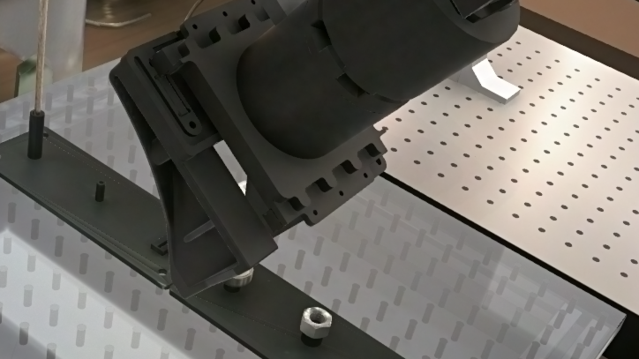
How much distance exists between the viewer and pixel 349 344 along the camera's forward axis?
668mm

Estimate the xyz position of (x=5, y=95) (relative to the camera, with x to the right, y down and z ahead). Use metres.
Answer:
(-0.710, -0.190, 2.230)

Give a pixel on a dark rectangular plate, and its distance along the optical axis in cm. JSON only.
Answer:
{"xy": [94, 198], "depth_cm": 73.8}

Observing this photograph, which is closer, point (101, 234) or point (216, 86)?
point (216, 86)

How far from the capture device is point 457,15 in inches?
13.36

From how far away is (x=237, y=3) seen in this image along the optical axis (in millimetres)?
434

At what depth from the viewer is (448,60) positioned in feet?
1.158

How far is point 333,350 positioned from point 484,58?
0.481 meters

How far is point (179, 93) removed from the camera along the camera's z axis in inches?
16.02

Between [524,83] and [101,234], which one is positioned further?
[524,83]

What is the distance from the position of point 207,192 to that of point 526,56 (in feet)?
2.570

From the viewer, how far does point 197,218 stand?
438mm

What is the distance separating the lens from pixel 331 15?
0.364 meters

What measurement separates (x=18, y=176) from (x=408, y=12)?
0.478m

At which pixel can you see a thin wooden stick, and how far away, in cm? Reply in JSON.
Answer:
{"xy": [41, 23], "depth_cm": 69.5}

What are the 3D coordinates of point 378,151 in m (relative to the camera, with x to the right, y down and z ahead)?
(0.026, -0.013, 0.447)

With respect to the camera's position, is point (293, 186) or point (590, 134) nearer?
point (293, 186)

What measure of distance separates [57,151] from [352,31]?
475 millimetres

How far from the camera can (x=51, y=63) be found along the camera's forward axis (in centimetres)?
132.4
